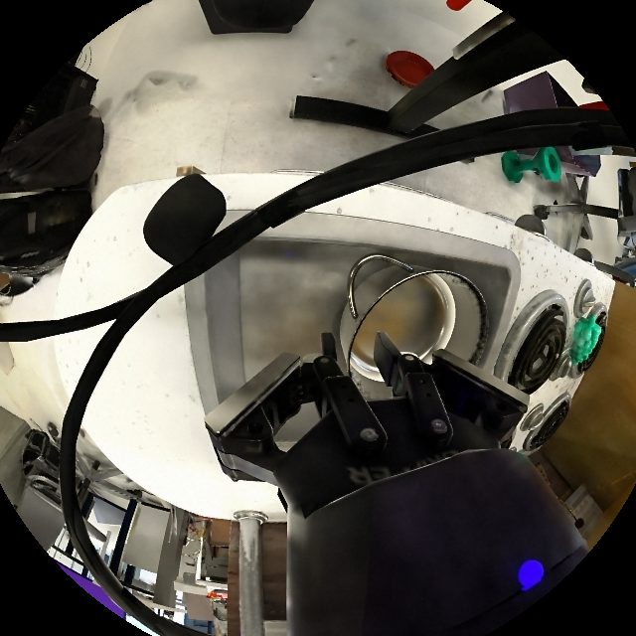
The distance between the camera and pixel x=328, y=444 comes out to 3 inches.
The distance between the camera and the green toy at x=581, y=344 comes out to 7 inches.
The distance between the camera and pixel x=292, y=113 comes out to 21 inches.
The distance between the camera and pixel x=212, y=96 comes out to 18 inches.
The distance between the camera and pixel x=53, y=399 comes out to 29 inches.
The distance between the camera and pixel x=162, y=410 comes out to 6 inches.
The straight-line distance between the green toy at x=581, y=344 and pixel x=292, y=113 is 32 inches.
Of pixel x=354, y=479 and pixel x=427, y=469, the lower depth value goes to pixel x=427, y=469.
